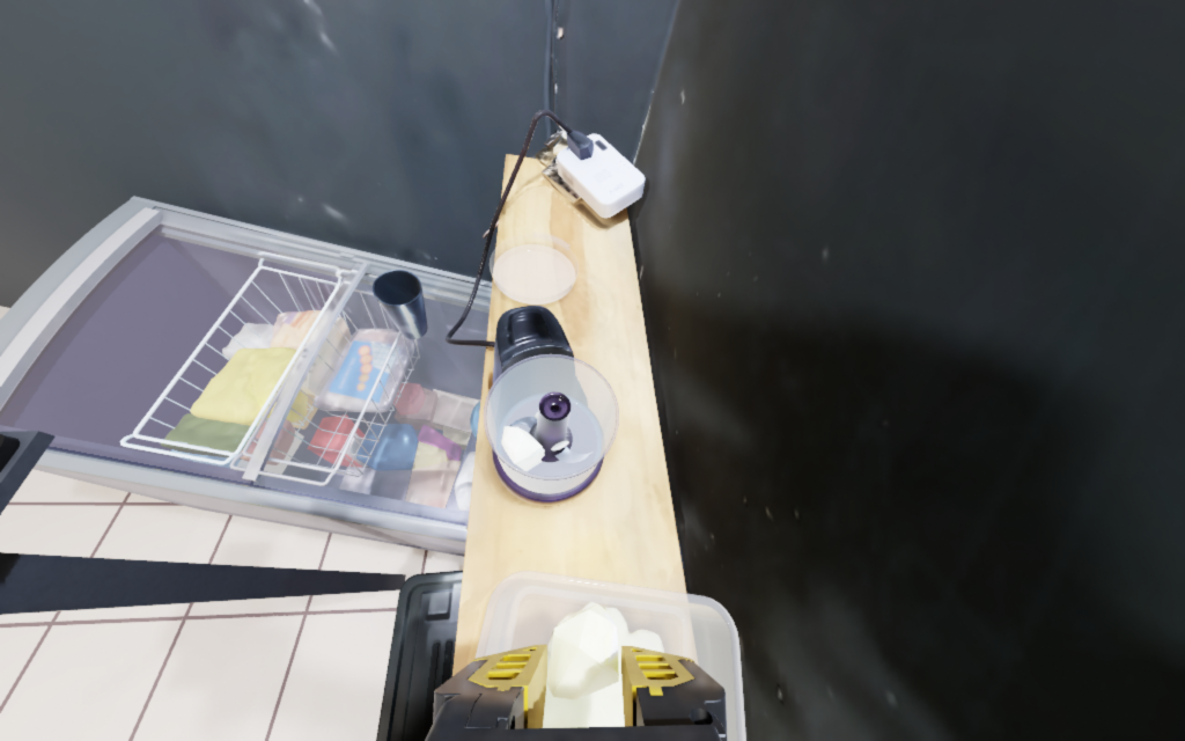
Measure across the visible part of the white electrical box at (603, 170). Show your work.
Physical size ≈ 8.1 cm
Opposite edges: (579, 195), (620, 154)
Size in the image = √((620 − 579)² + (195 − 154)²) = 58 px
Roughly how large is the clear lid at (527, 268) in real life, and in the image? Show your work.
Physical size ≈ 11.1 cm
Opposite edges: (489, 268), (578, 268)
Size in the image = 578 − 489 = 89 px
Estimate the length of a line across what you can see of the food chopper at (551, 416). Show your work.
Physical size ≈ 16.4 cm
Opposite edges: (551, 312), (551, 505)
Size in the image = 505 − 312 = 193 px
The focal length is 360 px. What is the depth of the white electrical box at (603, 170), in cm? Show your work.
Distance = focal length × physical size ÷ size in the image = 360 × 8.1 ÷ 58 = 50.3 cm
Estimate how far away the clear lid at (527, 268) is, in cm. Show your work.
Distance = focal length × physical size ÷ size in the image = 360 × 11.1 ÷ 89 = 44.9 cm
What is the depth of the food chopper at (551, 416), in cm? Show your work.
Distance = focal length × physical size ÷ size in the image = 360 × 16.4 ÷ 193 = 30.6 cm
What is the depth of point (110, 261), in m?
0.723
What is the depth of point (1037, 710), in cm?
11.1
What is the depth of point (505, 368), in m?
0.282
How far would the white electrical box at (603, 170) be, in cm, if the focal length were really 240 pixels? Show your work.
Distance = focal length × physical size ÷ size in the image = 240 × 8.1 ÷ 58 = 33.5 cm
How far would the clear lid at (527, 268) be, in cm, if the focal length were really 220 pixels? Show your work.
Distance = focal length × physical size ÷ size in the image = 220 × 11.1 ÷ 89 = 27.4 cm
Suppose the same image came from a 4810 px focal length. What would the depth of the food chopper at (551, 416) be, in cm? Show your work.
Distance = focal length × physical size ÷ size in the image = 4810 × 16.4 ÷ 193 = 408.7 cm
